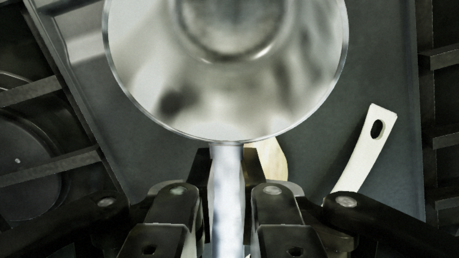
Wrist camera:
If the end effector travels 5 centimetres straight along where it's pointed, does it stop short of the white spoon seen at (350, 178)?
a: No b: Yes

b

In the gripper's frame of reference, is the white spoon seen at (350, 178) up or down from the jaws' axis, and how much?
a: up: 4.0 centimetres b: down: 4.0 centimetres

b

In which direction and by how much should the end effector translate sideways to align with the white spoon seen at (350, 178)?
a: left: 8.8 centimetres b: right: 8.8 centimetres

b

